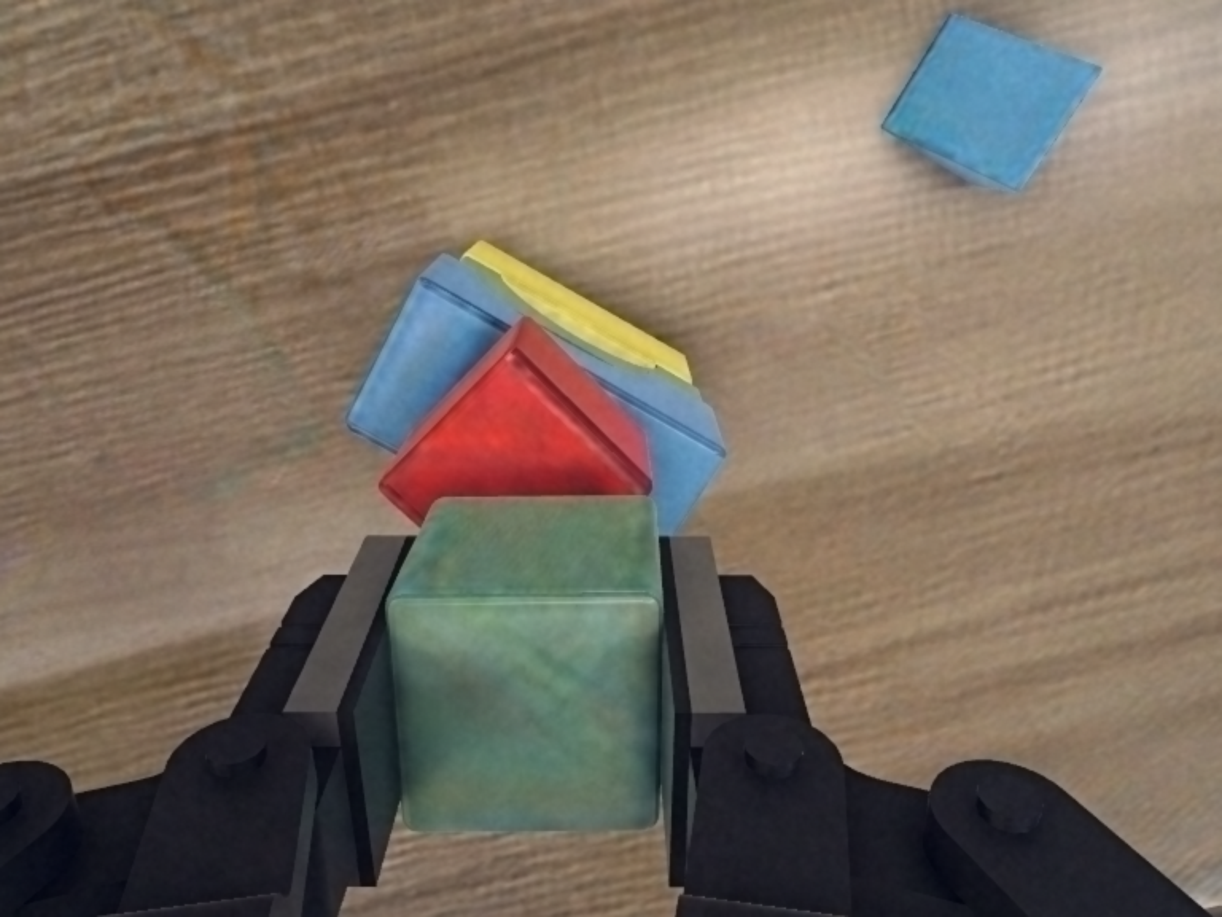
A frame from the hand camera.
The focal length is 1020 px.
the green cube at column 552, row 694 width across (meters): 0.029
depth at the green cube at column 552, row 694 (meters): 0.110
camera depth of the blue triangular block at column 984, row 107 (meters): 0.229
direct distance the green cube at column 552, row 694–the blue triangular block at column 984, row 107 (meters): 0.182
